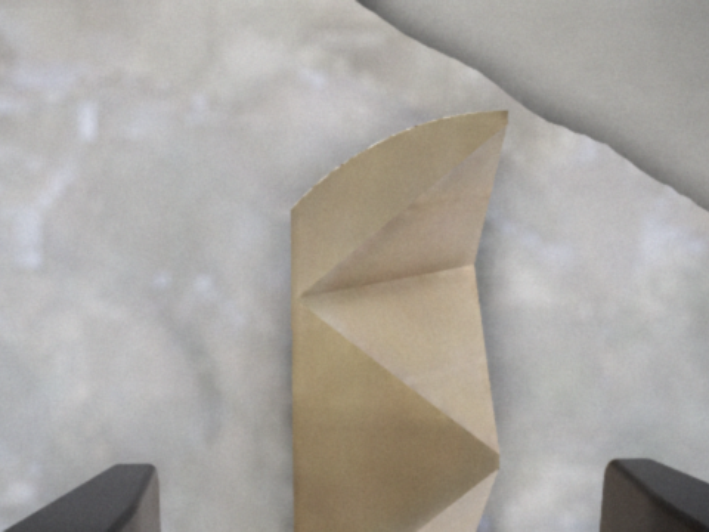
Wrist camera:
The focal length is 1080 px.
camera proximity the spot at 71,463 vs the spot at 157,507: the spot at 157,507
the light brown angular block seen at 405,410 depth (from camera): 5 inches
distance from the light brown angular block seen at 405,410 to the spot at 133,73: 2 inches
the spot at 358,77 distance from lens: 5 inches
